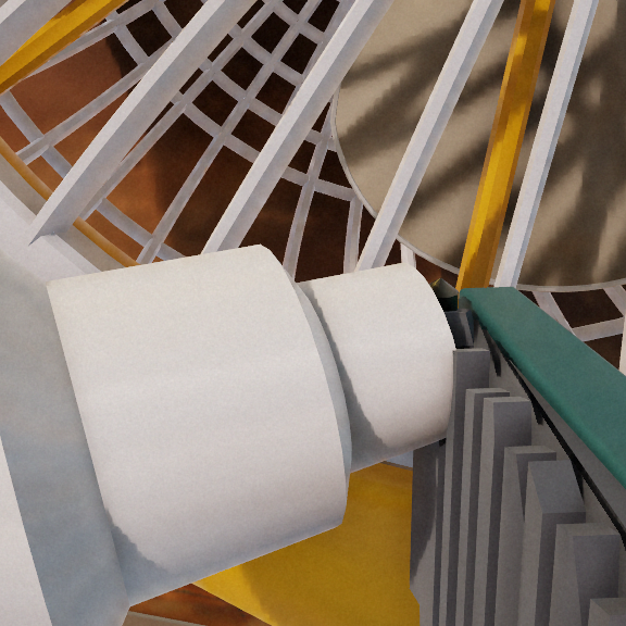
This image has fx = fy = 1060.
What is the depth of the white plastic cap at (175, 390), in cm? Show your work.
Physical size ≈ 2.0 cm
Edges: (175, 258), (175, 588)
Size in the image = 588 − 258 = 330 px
Depth = focal length × physical size ÷ size in the image = 1060 × 2.0 ÷ 330 = 6.4 cm
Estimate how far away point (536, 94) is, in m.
0.148
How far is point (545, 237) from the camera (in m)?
0.153
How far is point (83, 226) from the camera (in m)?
0.124
